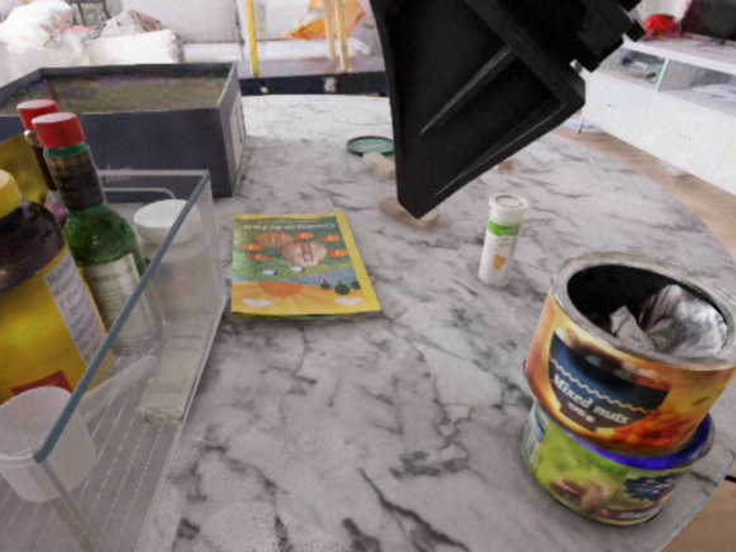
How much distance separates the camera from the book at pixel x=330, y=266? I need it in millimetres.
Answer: Roughly 455mm.
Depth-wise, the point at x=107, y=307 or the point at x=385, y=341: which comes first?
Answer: Pretty sure it's the point at x=107, y=307.
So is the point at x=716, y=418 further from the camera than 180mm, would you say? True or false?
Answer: true
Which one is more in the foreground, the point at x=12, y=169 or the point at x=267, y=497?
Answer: Going with the point at x=267, y=497.
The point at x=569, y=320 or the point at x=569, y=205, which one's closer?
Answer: The point at x=569, y=320 is nearer the lens.
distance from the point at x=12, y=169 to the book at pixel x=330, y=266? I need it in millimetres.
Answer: Straight line: 268mm.
